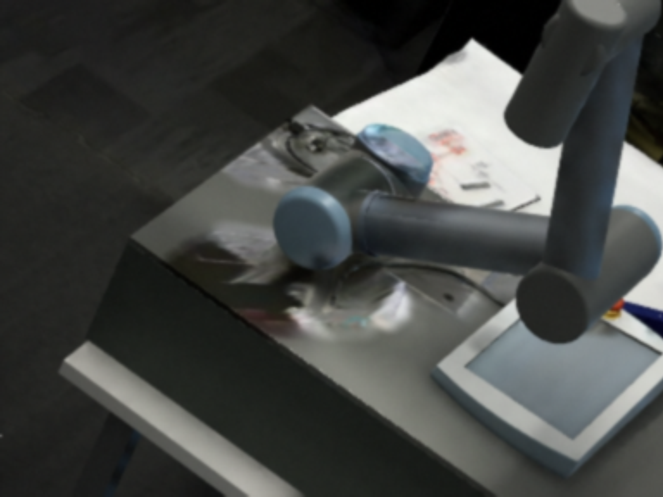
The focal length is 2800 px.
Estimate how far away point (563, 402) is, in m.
3.84
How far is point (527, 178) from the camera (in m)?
4.66
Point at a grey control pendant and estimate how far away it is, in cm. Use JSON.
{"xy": [620, 364], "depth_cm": 394.2}
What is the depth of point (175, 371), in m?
3.85
